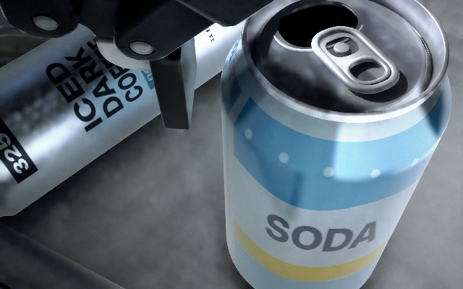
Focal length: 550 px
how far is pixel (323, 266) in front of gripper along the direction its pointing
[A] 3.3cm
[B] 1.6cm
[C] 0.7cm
A
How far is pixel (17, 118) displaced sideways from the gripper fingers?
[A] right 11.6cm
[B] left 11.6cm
B
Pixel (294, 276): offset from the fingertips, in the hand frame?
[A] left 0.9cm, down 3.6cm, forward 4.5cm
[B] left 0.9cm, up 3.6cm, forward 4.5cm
A
